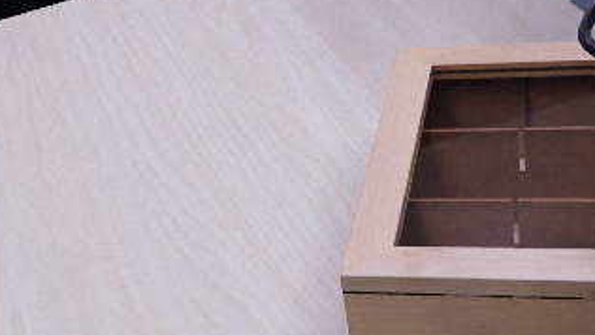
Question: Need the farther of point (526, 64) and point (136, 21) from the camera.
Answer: Point (136, 21)

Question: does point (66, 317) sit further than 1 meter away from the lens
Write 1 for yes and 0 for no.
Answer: 0

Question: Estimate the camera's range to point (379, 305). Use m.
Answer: 0.594 meters

